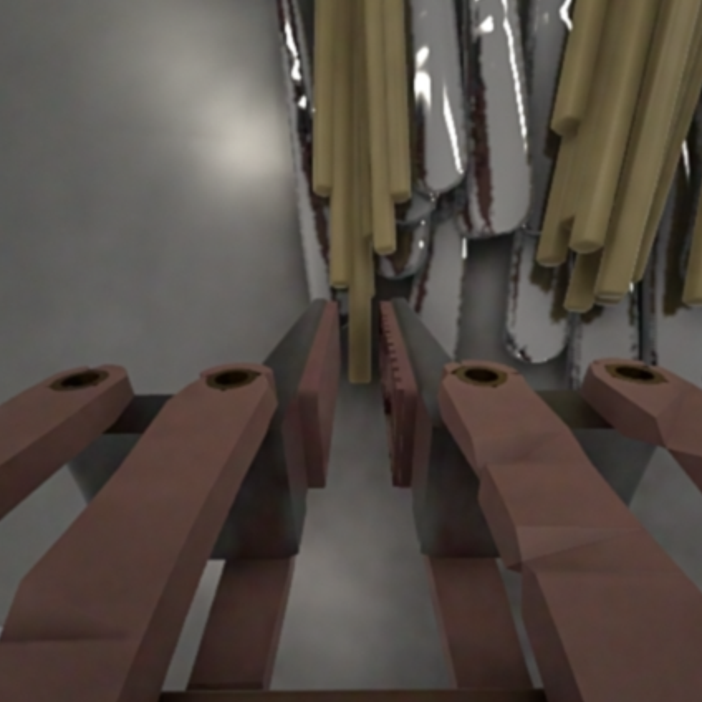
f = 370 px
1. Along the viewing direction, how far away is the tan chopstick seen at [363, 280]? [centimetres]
11.7
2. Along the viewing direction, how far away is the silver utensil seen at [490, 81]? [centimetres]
10.8
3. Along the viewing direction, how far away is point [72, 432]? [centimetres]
3.7
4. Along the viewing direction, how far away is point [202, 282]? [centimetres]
14.9
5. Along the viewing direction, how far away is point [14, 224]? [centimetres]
18.3
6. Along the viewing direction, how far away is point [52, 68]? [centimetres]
18.4
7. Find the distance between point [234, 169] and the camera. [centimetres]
15.1
